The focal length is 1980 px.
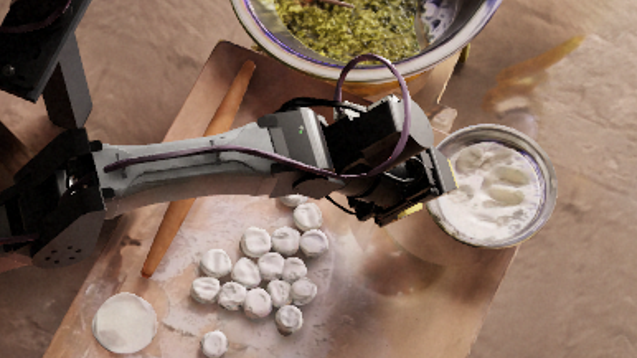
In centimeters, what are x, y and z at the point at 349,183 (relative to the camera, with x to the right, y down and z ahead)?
(3.1, 0.5, 202.7)

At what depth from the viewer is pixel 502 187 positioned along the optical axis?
87.41 inches

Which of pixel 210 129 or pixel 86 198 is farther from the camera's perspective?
pixel 210 129

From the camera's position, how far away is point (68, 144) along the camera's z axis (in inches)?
74.84

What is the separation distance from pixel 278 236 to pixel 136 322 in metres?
0.184

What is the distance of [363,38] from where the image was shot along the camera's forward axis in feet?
7.617

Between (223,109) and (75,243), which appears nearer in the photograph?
(75,243)

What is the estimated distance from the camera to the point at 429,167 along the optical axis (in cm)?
209.2

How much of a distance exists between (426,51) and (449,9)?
0.483 ft

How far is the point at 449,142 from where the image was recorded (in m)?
2.224

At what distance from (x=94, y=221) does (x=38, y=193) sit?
0.079m

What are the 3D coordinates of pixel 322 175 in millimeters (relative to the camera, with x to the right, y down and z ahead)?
(4, -3, 1969)

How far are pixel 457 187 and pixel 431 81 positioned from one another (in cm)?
36.2

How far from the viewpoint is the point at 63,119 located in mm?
2551

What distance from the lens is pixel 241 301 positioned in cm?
218.2

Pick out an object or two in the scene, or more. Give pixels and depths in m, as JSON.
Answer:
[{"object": "white dough disc", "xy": [134, 324], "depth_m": 2.180}, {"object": "brown wooden rolling pin", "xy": [182, 208], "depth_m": 2.214}]

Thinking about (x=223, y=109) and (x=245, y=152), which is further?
(x=223, y=109)

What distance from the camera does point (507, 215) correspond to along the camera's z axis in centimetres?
220.8
